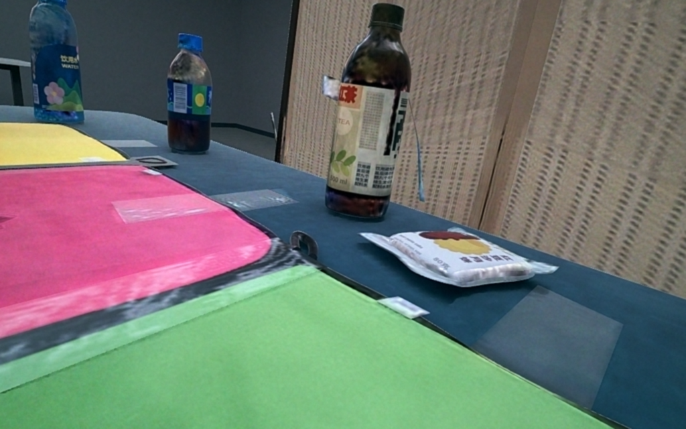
- more distant: the spot at pixel (452, 270) or the dark brown bottle at (351, 171): the dark brown bottle at (351, 171)
- depth order the white snack packet at (448, 257) vs the yellow mat at (41, 147) - farther: the yellow mat
- the clear blue bottle at (46, 21)/the spot at pixel (29, 385) farther from lens: the clear blue bottle at (46, 21)
- the pink mat at (80, 209) compared to the small cola bottle at (183, 80), nearer: the pink mat
- the spot at pixel (554, 375)/the spot at pixel (645, 271) closer to camera: the spot at pixel (554, 375)
- the clear blue bottle at (46, 21) / the white snack packet at (448, 257) distance: 0.72 m
